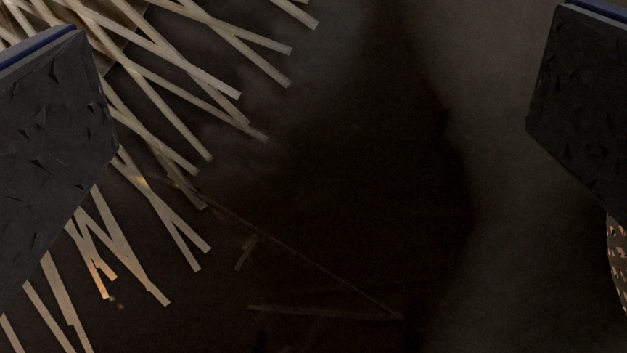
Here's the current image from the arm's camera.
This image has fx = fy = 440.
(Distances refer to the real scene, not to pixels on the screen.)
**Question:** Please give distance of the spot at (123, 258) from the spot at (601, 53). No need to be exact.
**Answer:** 29cm

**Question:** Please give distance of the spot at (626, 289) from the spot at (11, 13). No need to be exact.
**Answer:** 35cm

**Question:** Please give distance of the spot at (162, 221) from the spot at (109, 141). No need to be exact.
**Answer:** 21cm

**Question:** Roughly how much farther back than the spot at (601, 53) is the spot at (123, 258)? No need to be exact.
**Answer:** 22cm

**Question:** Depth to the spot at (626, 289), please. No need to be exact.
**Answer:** 21cm

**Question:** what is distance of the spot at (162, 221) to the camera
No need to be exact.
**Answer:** 29cm

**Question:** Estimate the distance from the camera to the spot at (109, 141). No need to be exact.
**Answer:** 9cm

